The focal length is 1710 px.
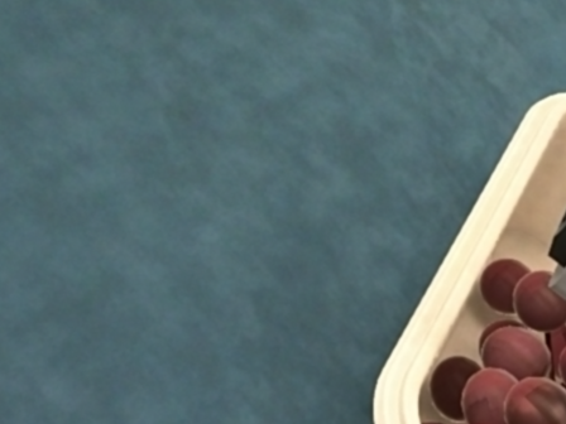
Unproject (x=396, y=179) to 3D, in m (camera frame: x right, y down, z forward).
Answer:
(0.037, -0.010, 0.558)

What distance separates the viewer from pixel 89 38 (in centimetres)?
53.0

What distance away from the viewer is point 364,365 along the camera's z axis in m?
0.501

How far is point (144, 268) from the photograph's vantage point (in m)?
0.485

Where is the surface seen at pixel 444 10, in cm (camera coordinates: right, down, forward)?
(5.9, -7.5, 62.8)

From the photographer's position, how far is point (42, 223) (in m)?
0.478

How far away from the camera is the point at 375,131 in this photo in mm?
567

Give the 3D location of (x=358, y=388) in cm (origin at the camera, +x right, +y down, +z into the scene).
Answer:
(2.2, 5.1, 49.5)

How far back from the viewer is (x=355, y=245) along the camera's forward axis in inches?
20.87

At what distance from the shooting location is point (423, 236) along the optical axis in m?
0.547

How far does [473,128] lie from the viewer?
0.593 meters

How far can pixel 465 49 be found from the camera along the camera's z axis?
61.9 cm
